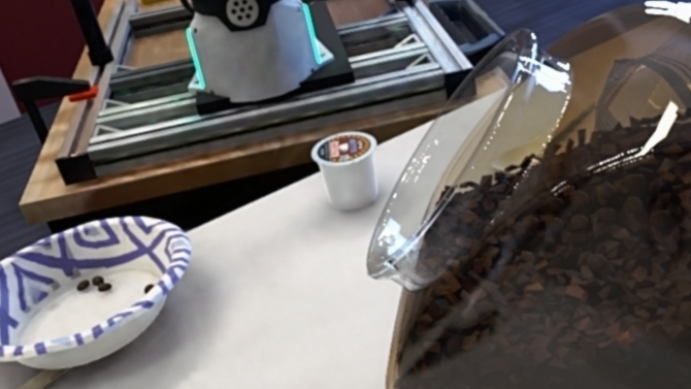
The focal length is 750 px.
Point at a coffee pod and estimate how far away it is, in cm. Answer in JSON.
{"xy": [342, 172], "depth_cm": 56.0}
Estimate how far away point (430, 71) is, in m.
0.94
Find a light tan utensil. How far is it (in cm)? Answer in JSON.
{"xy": [33, 386], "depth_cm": 46.0}
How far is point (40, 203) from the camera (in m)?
0.88
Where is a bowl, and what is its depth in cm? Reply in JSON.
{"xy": [5, 310], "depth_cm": 50.7}
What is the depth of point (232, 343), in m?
0.47
